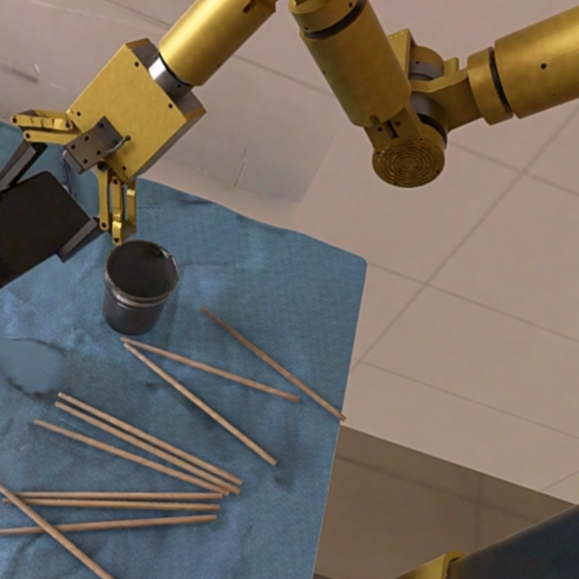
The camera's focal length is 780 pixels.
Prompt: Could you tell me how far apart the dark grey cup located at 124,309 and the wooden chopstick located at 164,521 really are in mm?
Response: 242 millimeters

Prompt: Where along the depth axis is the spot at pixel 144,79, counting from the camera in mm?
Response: 677 millimeters

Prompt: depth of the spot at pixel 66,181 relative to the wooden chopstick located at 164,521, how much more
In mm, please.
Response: 184 millimeters

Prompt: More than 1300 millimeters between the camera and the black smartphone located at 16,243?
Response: no

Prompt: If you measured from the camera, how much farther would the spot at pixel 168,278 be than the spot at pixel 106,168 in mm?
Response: 200 millimeters

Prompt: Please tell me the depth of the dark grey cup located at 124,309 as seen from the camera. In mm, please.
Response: 893 millimeters

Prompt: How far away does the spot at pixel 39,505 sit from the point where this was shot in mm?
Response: 812 millimeters

